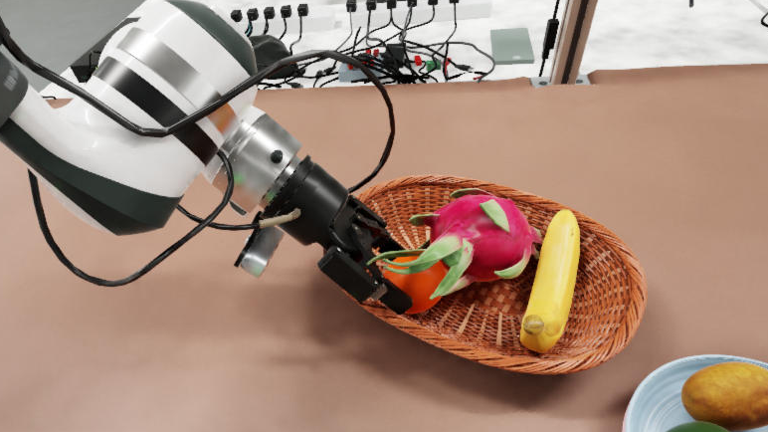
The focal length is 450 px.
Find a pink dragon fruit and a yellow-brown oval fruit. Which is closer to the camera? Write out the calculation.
Pink dragon fruit: at (502, 249), depth ≈ 47.3 cm
Yellow-brown oval fruit: at (744, 395), depth ≈ 36.0 cm
Comparison: 36.0 < 47.3
Answer: yellow-brown oval fruit
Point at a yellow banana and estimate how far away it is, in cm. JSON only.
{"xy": [554, 269], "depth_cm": 48.3}
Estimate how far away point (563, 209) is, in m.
0.514
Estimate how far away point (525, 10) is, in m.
1.092
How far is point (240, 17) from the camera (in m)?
1.172
